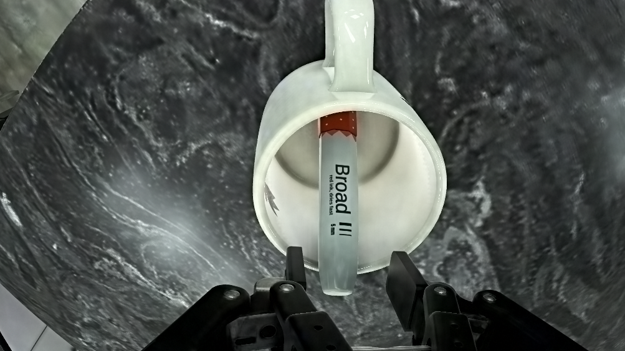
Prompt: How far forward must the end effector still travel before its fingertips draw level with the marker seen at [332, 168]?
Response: Around 3.0 cm

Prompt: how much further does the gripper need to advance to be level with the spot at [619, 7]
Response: Around 6.9 cm

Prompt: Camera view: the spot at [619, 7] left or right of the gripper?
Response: Right

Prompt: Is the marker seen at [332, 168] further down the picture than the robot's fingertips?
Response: No

